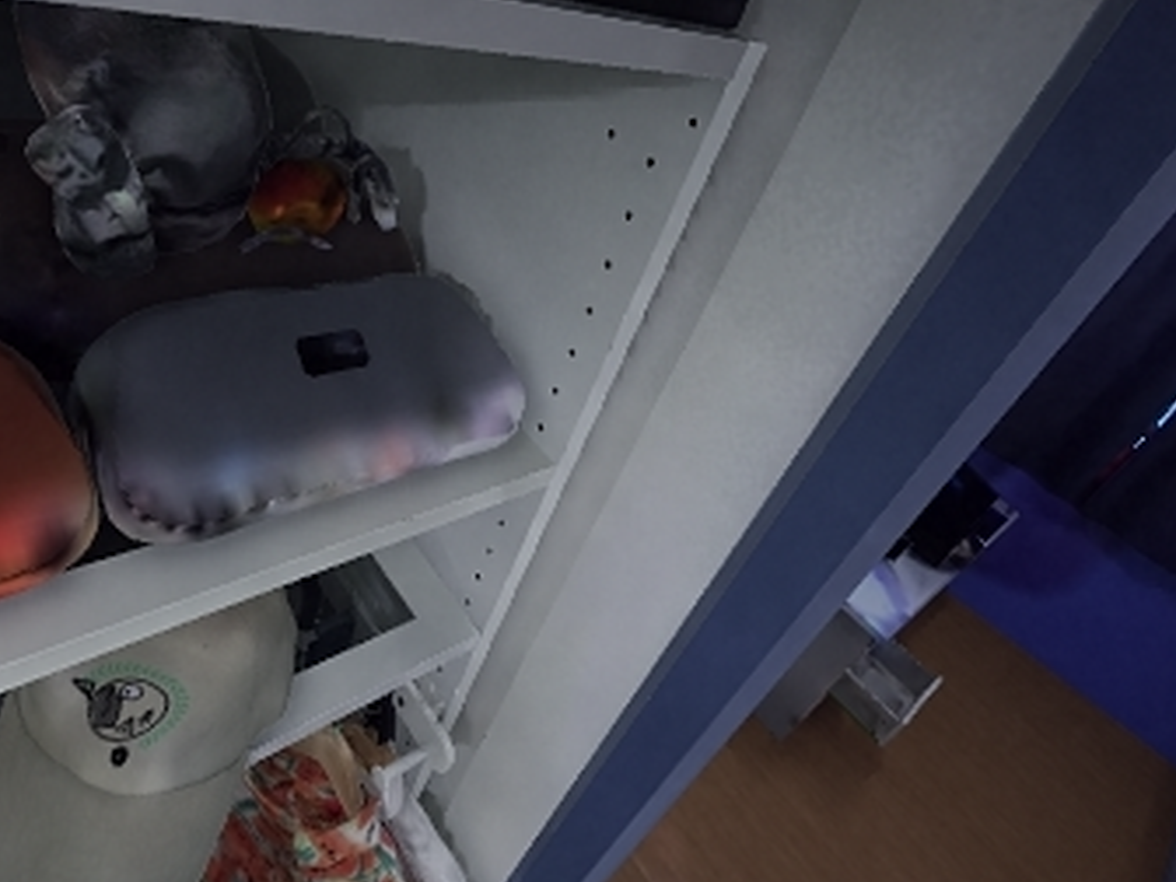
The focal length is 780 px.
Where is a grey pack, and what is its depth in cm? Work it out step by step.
Location: (278, 432)
Opposite edges: (257, 287), (325, 499)
Size in pixels = sqrt((325 - 257)^2 + (499 - 287)^2) = 223 px
Real size: about 12.2 cm
Distance from the camera = focal length * real size / size in pixels = 780 * 12.2 / 223 = 42.7 cm
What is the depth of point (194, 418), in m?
0.39
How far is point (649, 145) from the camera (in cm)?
41.3
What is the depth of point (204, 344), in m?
0.40
